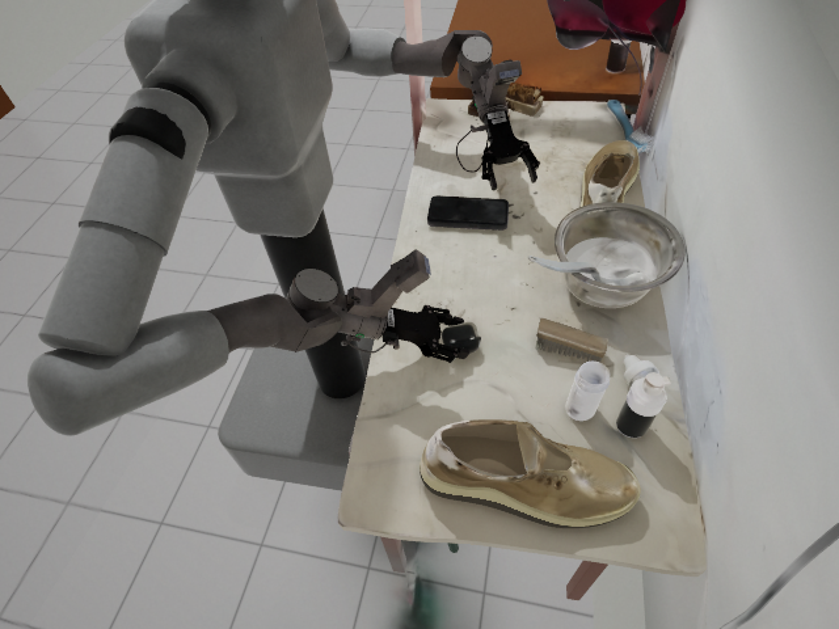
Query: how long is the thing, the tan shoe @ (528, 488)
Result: It measures roughly 0.284 m.
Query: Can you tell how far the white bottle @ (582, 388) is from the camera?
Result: Close to 0.770 m.
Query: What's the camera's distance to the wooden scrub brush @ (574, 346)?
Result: Estimated at 0.883 m.
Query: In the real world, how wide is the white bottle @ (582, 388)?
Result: Approximately 0.045 m.
